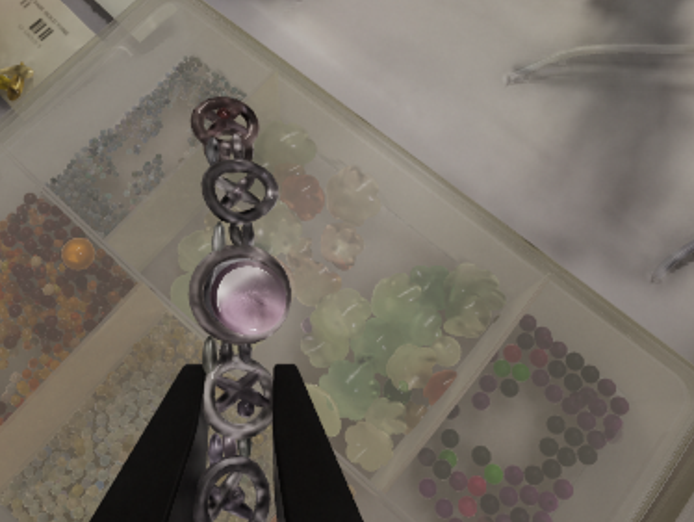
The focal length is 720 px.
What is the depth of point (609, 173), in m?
0.219
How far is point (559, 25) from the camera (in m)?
0.240
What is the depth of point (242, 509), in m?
0.118
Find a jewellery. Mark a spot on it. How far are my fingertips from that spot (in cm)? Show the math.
Where the fingertips would meet: pixel (235, 380), depth ~ 13.0 cm
Jewellery: pixel (249, 298), depth ~ 12.8 cm
Ahead = object depth - fingertip depth = 12.8 - 13.0 = -0.2 cm
Right of the fingertips ~ 0.3 cm
Down from the fingertips ~ -1.5 cm
Straight-line distance = sqrt(ahead**2 + right**2 + down**2) = sqrt((-0.2)**2 + 0.3**2 + (-1.5)**2) = 1.5 cm
